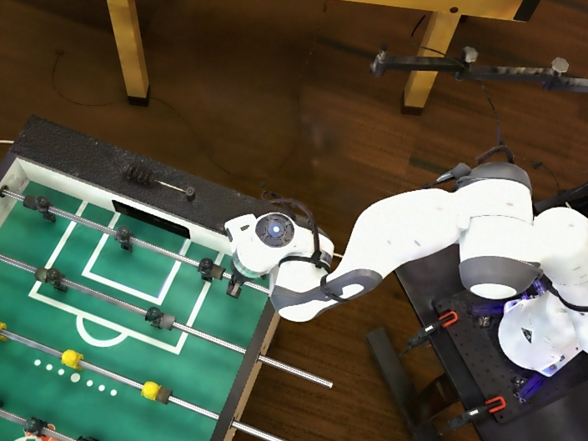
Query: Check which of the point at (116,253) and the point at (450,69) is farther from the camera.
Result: The point at (116,253) is the more distant one.
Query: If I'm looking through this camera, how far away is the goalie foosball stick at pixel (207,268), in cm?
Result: Around 150cm.
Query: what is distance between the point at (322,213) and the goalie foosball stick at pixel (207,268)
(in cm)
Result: They're about 109cm apart.
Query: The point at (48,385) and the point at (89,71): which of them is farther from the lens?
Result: The point at (89,71) is further away.
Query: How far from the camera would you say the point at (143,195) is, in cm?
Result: The point at (143,195) sits about 156cm away.
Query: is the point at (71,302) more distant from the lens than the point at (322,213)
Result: no
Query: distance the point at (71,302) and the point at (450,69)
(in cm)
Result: It comes to 99cm.
